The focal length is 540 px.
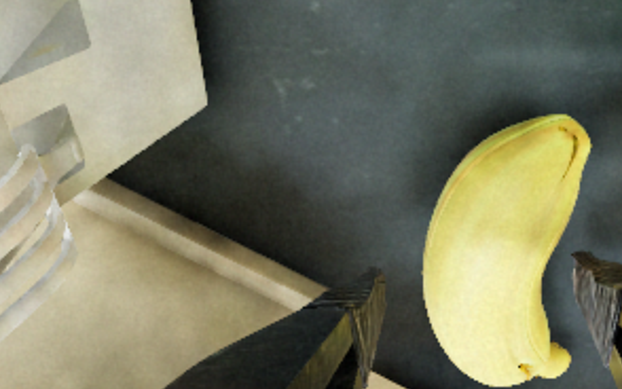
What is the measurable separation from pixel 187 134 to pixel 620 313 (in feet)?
0.46

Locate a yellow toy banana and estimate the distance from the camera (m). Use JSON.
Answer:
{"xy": [479, 330], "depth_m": 0.134}

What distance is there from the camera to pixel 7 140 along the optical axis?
4.28 inches

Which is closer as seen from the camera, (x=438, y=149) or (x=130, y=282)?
(x=438, y=149)

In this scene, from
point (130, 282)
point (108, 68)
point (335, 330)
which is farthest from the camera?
point (130, 282)

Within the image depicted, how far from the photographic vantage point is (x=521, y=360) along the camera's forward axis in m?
0.14

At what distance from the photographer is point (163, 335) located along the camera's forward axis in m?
0.18

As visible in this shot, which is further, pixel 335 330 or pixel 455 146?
pixel 455 146

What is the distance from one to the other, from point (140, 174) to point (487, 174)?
0.426ft

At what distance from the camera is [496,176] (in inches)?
4.61

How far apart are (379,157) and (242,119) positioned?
0.04 m

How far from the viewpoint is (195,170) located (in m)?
0.19

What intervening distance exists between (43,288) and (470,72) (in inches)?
4.03

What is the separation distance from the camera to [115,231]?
0.669 ft

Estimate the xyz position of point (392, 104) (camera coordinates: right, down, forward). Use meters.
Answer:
(0.024, -0.025, 0.149)

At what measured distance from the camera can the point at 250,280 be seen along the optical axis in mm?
194

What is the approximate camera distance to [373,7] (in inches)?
5.42

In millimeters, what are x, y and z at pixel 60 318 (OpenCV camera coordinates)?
(-69, 37, 175)
